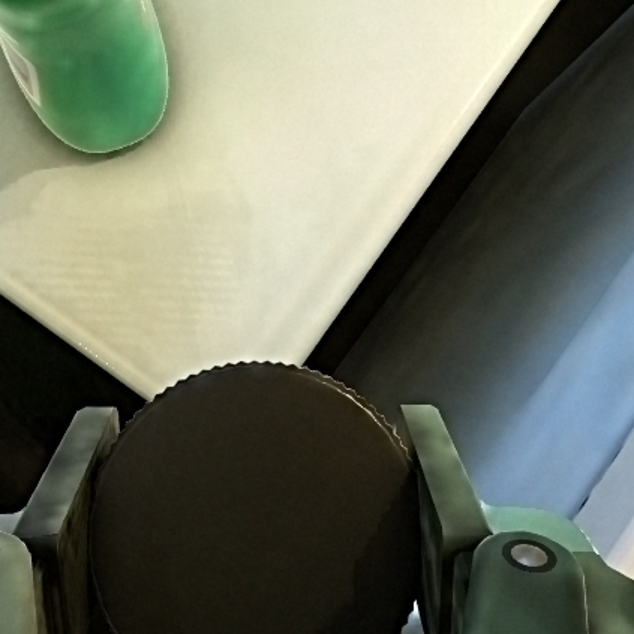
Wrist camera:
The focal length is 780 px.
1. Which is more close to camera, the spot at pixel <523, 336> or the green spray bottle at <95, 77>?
The green spray bottle at <95, 77>.
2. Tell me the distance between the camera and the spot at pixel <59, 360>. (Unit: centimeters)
118.8 cm.
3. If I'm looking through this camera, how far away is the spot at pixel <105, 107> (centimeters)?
26.4 cm.
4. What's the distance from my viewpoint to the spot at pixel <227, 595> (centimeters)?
10.8 cm.
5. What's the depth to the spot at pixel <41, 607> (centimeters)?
9.1 cm.
